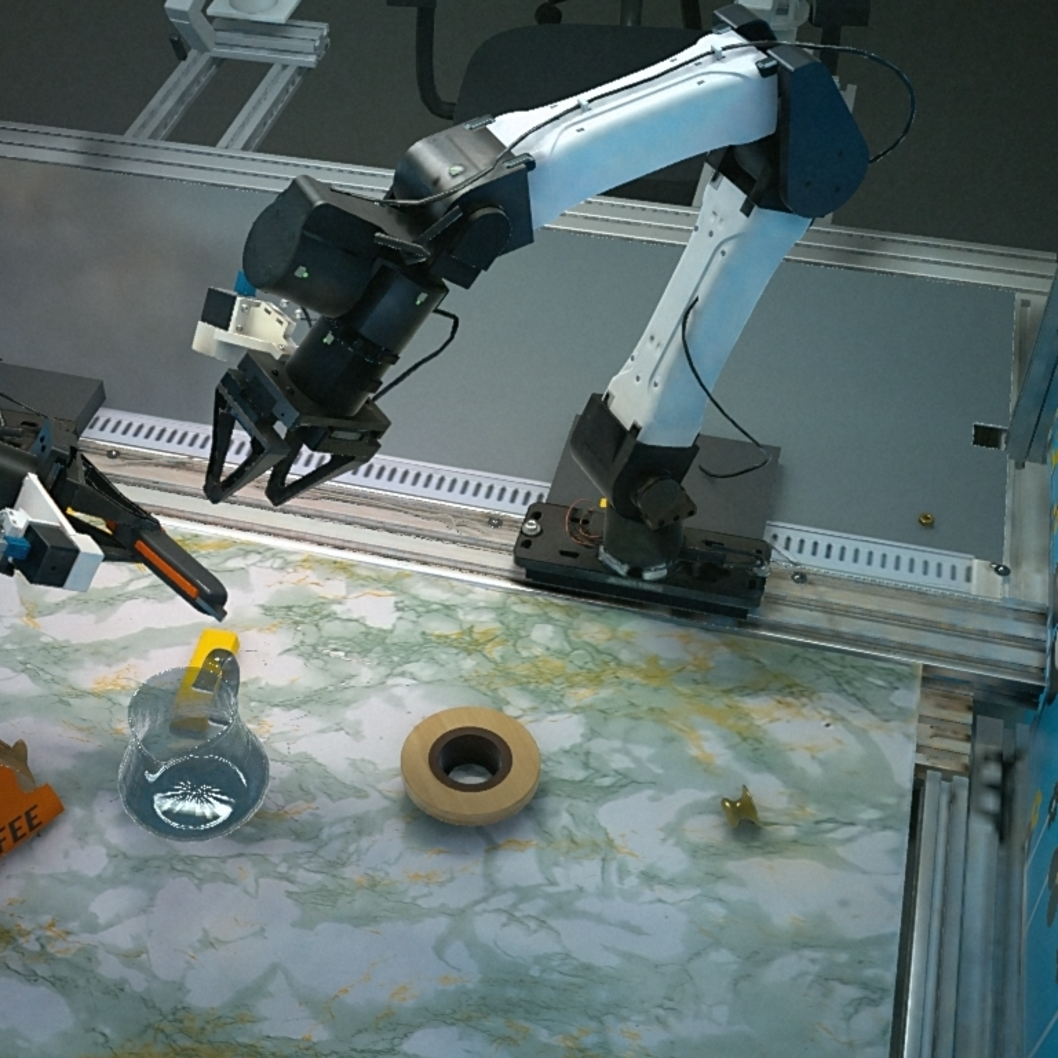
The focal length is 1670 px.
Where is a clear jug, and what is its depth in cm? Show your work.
Pixel: (203, 737)
Edge pixels: (161, 672), (213, 838)
Apparent span = sqrt((213 - 161)^2 + (838 - 672)^2) = 174 px
Real span ≈ 12.2 cm
Distance = focal length * real span / apparent span = 1670 * 12.2 / 174 = 117.1 cm
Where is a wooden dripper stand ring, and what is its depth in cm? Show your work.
Pixel: (473, 805)
Edge pixels: (401, 765), (539, 765)
Apparent span = 539 - 401 = 138 px
Real span ≈ 9.9 cm
Distance = focal length * real span / apparent span = 1670 * 9.9 / 138 = 119.8 cm
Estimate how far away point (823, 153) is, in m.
1.09
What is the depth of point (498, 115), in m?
2.48
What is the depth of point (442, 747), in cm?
120.7
